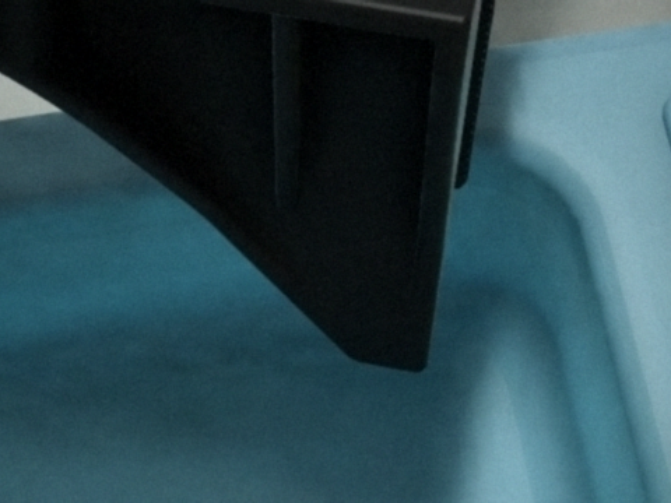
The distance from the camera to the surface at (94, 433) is 41.3 centimeters.
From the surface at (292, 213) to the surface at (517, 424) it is 12.8 centimeters.
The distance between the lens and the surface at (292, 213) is 29.8 centimeters.
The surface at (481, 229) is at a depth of 40.0 centimeters.
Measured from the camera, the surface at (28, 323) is 40.8 centimeters away.
